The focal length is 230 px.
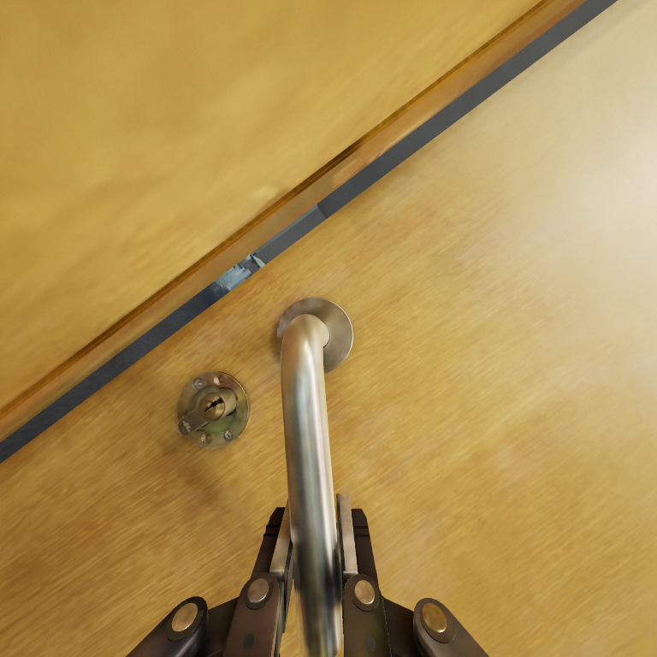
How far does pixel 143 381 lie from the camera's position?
0.15 m

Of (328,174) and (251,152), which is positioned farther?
(328,174)

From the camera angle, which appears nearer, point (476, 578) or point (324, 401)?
point (324, 401)

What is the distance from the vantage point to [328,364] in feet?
0.46

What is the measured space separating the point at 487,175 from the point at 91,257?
0.667 ft

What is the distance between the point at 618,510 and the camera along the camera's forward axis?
0.13m

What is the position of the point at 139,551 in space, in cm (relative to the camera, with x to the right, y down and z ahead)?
(-12.1, 14.3, 14.4)

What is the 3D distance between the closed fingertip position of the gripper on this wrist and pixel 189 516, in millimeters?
94

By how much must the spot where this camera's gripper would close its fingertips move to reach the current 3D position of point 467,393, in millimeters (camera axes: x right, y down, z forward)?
(89, -52, 25)

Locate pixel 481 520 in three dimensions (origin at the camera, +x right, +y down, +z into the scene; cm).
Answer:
(8.9, 11.1, 13.1)

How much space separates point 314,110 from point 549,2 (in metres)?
0.11

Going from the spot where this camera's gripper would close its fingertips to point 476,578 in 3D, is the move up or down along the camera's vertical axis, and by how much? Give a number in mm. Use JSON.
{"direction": "down", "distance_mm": 52}

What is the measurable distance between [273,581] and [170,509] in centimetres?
11.9

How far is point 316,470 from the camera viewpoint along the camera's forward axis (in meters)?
0.08

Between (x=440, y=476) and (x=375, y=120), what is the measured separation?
0.18m

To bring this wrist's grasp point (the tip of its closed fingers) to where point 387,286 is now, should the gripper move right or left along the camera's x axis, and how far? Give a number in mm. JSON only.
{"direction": "right", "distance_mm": 43}

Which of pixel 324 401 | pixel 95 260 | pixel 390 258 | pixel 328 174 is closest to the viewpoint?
pixel 95 260

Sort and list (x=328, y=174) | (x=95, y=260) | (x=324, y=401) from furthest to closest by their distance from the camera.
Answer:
1. (x=328, y=174)
2. (x=324, y=401)
3. (x=95, y=260)

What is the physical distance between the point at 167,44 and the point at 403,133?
0.14 m

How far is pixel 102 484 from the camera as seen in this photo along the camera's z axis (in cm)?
14.9

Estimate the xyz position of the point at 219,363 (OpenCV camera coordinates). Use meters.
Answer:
(-0.072, 0.023, 0.149)

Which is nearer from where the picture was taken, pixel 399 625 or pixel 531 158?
pixel 399 625

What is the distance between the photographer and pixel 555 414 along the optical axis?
0.433 feet

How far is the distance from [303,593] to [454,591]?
0.361 feet

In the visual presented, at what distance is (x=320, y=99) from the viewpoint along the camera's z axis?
0.211 feet

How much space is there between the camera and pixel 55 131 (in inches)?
1.51

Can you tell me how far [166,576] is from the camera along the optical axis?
0.14m
